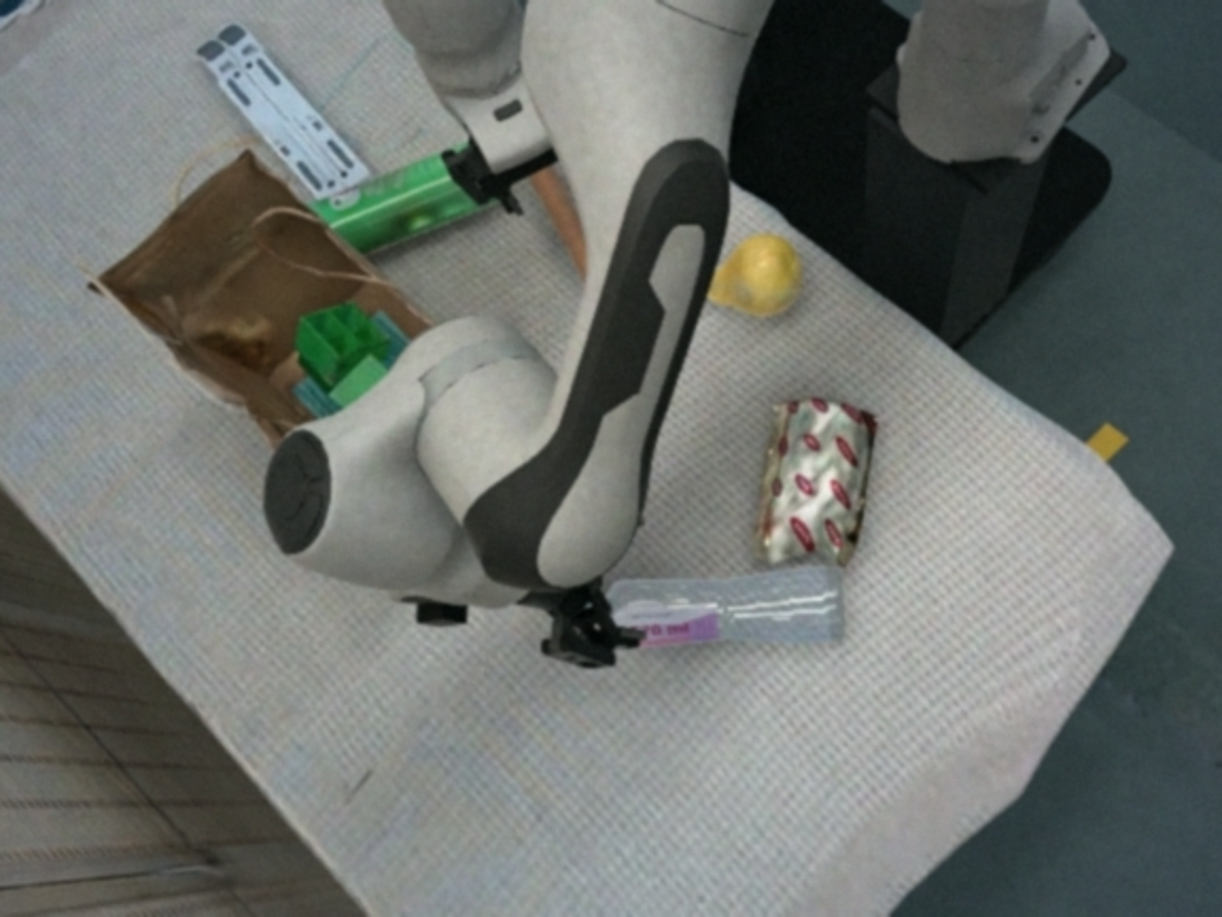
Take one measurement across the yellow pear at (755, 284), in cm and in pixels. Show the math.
Real span: about 7.6 cm
Edge pixels: (746, 312), (772, 235)
Span in the image = sqrt((772 - 746)^2 + (312 - 235)^2) = 81 px
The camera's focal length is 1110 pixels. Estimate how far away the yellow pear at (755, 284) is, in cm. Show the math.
Distance from the camera = focal length * real span / span in the image = 1110 * 7.6 / 81 = 104.1 cm
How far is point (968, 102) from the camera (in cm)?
103.5
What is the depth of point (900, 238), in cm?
131.7
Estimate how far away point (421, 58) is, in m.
0.802
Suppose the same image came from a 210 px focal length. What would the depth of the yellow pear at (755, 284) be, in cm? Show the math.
Distance from the camera = focal length * real span / span in the image = 210 * 7.6 / 81 = 19.7 cm
